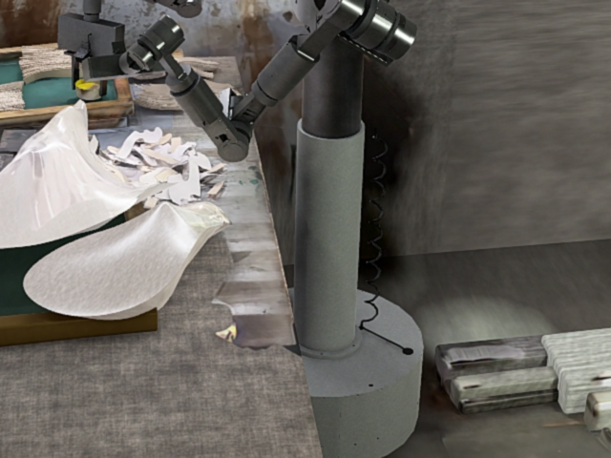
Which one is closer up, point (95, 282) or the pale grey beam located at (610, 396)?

Point (95, 282)

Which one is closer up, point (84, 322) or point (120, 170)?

Point (84, 322)

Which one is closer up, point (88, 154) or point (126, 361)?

Point (126, 361)

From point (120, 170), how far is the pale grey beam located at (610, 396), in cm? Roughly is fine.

144 centimetres

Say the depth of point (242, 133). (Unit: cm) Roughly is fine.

305 centimetres

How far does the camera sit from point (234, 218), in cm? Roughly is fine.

320 centimetres

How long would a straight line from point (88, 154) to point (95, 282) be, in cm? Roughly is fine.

49 centimetres

